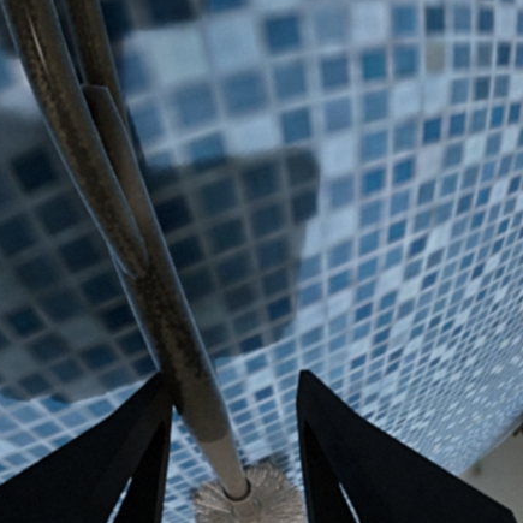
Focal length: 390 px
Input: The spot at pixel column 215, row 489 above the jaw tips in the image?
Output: no
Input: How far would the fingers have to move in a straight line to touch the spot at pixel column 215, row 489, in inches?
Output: 4.8
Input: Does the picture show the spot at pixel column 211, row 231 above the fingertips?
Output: yes
